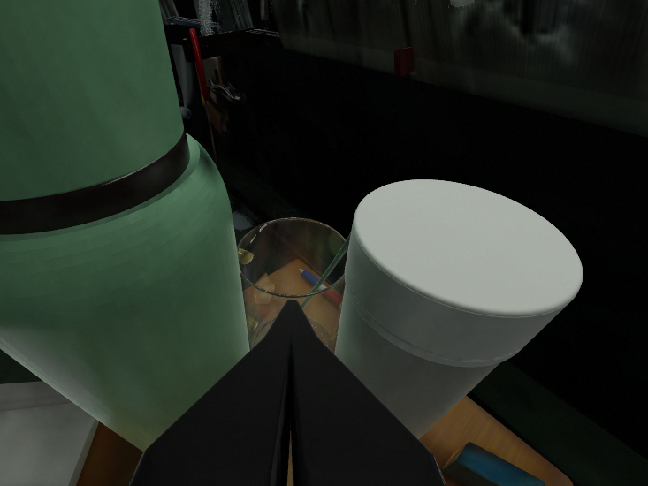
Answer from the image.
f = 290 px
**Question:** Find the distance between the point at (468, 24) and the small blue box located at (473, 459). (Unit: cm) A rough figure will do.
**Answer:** That's roughly 35 cm.

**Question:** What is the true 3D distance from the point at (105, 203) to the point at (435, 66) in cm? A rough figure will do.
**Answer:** Best guess: 35 cm.

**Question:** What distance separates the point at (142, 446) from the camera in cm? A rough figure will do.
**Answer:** It's 13 cm away.

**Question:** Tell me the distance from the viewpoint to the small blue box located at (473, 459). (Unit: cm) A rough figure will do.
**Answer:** Roughly 18 cm.

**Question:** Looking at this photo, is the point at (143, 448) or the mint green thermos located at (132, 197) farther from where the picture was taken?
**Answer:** The point at (143, 448) is farther.

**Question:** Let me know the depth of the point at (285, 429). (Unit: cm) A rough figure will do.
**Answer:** 9 cm or so.

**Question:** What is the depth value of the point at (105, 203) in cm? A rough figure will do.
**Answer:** Its depth is about 6 cm.

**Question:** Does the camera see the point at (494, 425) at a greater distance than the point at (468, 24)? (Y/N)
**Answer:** N

